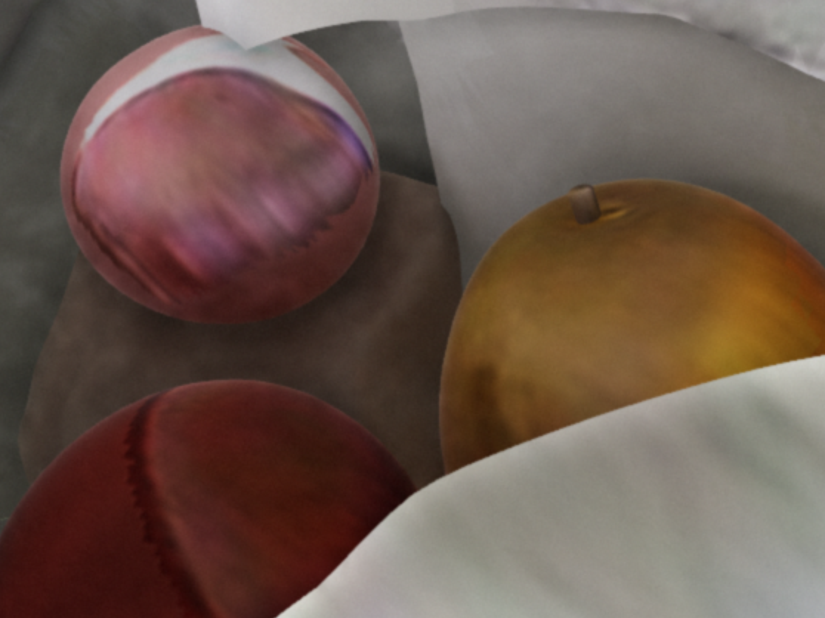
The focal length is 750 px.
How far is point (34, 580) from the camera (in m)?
0.07
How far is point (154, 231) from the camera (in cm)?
9.7
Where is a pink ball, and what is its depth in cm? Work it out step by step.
Location: (189, 229)
Endpoints: (62, 157), (378, 195)
Span in pixels = √((378 - 62)² + (195 - 157)²) = 318 px
Actual span ≈ 4.3 cm
Depth = focal length × actual span / span in pixels = 750 × 4.3 / 318 = 10.1 cm
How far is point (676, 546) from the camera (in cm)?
3.0
